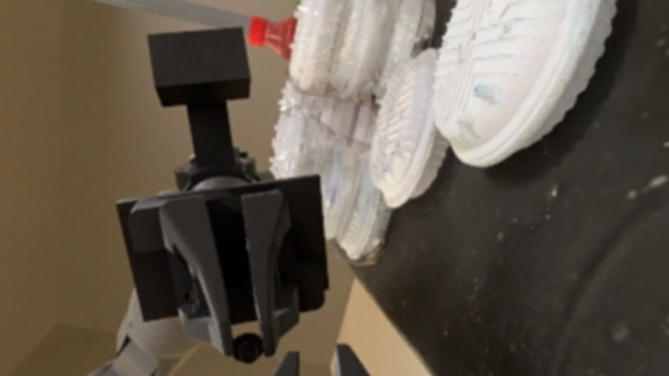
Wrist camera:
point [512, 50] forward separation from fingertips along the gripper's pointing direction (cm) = 20.4
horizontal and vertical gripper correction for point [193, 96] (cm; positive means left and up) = +5.7, +3.6
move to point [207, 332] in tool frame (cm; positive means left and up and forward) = +4.2, -3.9, +5.8
